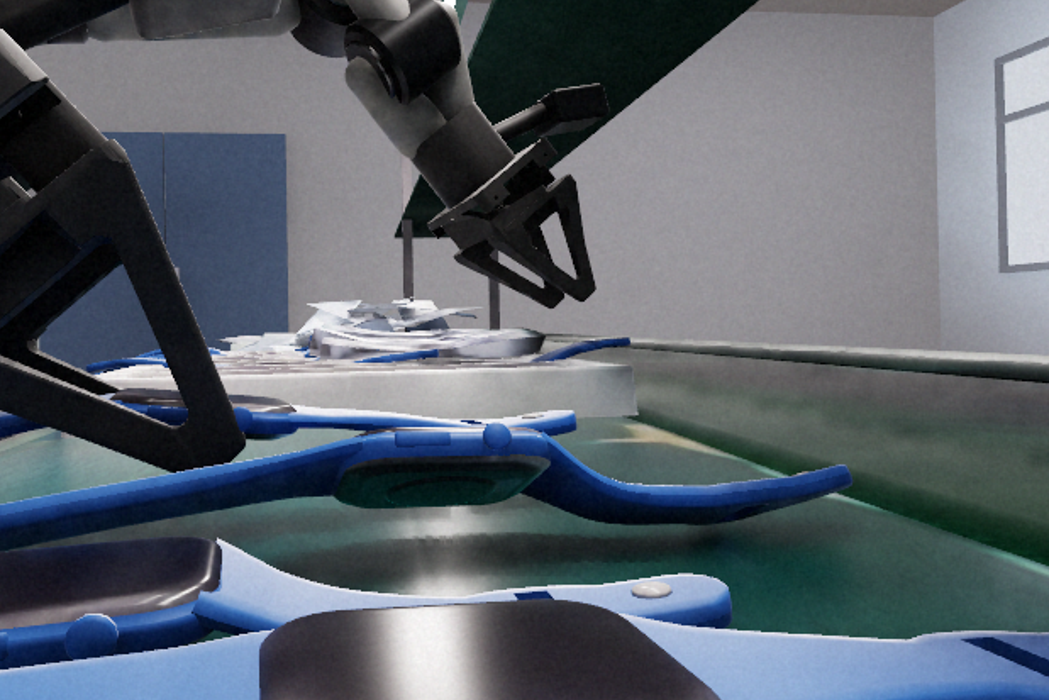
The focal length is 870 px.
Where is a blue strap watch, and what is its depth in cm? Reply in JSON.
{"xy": [502, 466], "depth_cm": 19.0}
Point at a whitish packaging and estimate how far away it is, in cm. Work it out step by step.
Pixel: (522, 338)
Edge pixels: (320, 352), (543, 340)
Apparent size = sqrt((543 - 320)^2 + (352 - 340)^2) = 223 px
Physical size: about 16.8 cm
Distance = focal length * physical size / apparent size = 870 * 16.8 / 223 = 65.5 cm
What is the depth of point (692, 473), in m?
0.302
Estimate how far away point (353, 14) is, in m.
0.527
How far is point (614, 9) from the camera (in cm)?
110.5
